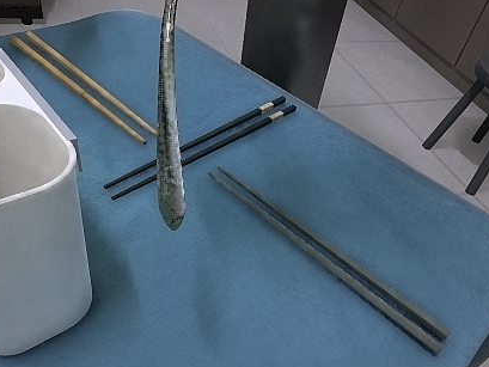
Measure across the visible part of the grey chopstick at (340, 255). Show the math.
True size: about 23.5 cm
Opposite edges: (224, 168), (448, 336)
Size in the image = sqrt((448 - 224)^2 + (336 - 168)^2) = 280 px
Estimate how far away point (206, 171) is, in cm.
40.2
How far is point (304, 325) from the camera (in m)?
0.31
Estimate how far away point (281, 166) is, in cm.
42.6
